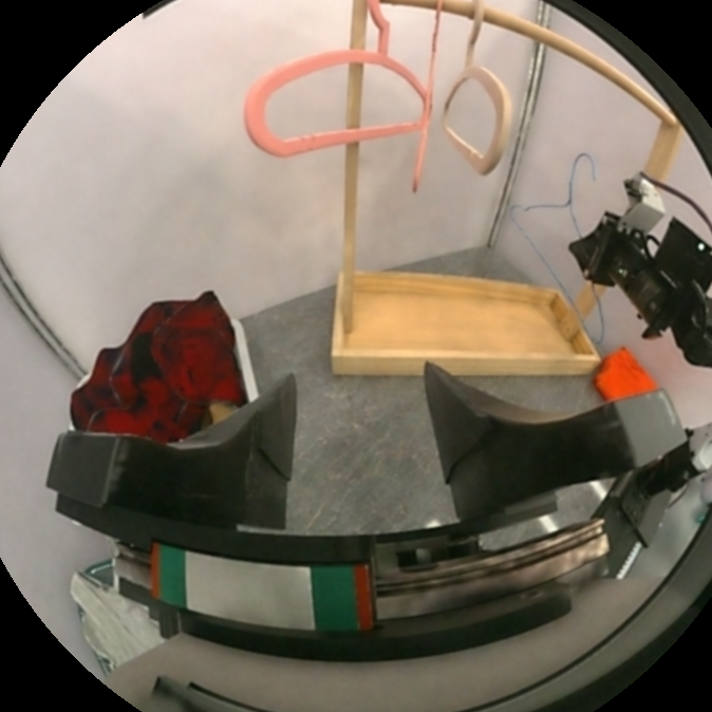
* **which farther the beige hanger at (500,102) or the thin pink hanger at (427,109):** The thin pink hanger.
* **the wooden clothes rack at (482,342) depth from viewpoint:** 54 centimeters.
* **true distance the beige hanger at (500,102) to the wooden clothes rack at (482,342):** 48 centimeters.
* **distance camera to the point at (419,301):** 62 centimeters.
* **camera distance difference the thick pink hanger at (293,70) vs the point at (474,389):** 3 centimeters.
